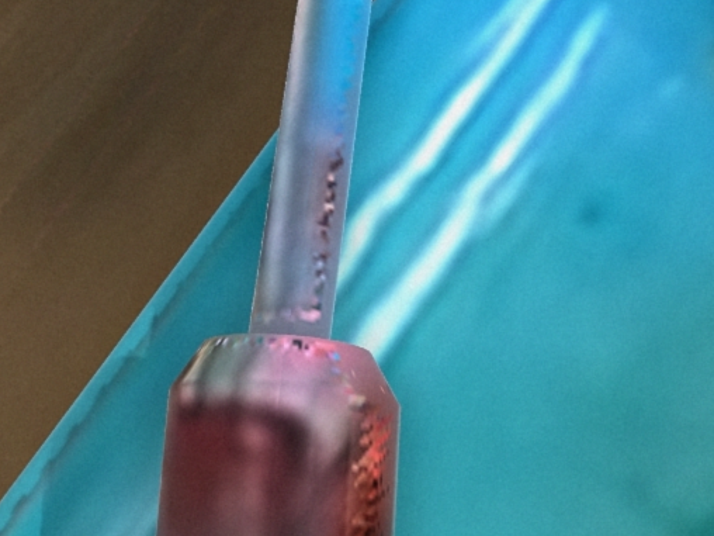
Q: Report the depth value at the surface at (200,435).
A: ~105 mm
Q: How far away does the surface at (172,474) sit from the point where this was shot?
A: ~107 mm
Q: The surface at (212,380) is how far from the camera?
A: ~105 mm
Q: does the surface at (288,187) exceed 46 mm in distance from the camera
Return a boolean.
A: true
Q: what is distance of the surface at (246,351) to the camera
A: ~106 mm
